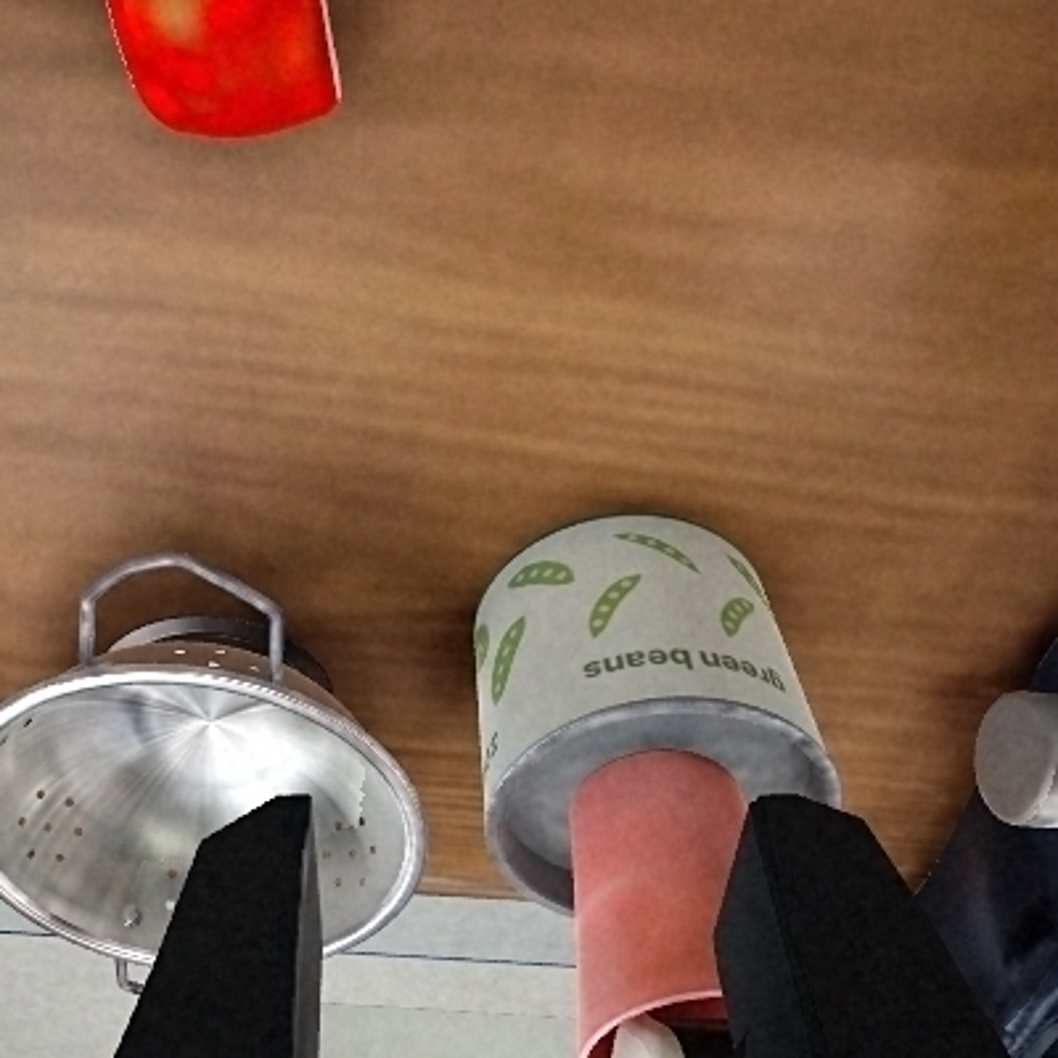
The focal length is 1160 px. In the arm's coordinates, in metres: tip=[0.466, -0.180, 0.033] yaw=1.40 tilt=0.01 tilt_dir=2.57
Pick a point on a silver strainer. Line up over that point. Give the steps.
Silver strainer: pixel (199, 720)
Where the gripper would land: (475, 323)
Offset right in the picture ≈ -0.061 m
Offset up in the picture ≈ -0.099 m
Picture right, in the arm's axes = (cos(yaw), sin(yaw)) = (cos(1.40), sin(1.40)) = (0.170, 0.985)
Picture up, in the arm's axes = (-sin(yaw), cos(yaw)) = (-0.985, 0.170)
Move = offset right × picture right + offset up × picture up = -0.061 × (0.170, 0.985) + (-0.099) × (-0.985, 0.170) = (0.087, -0.077) m
New position = tip + move = (0.466, -0.180) + (0.087, -0.077) = (0.553, -0.257) m
Distance to move = √(0.087² + (-0.077)²) = 0.116 m
Lined up already (within 0.02 m)? 0.116 ≥ 0.02, so no
